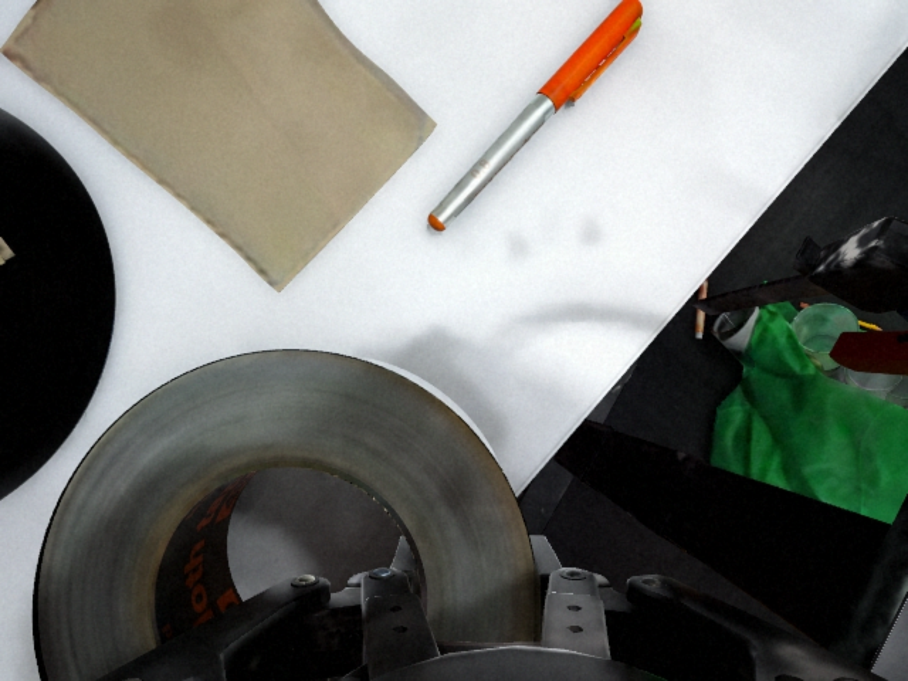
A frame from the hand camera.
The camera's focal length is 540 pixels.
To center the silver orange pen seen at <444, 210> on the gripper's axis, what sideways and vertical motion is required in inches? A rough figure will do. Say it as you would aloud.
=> Zero inches left; five inches up.
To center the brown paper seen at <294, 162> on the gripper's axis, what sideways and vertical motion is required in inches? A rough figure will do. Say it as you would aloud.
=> Three inches left; six inches up.
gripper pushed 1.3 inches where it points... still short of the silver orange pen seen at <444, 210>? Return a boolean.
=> True
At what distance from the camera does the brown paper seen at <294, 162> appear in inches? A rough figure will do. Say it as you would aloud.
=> Ten inches.
